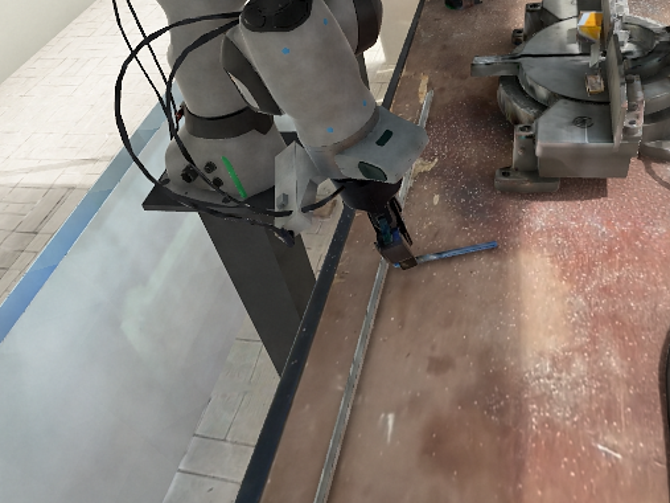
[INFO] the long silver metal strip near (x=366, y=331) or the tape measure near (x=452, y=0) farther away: the tape measure
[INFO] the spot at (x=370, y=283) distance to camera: 75.9 cm
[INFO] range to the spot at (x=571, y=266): 71.2 cm
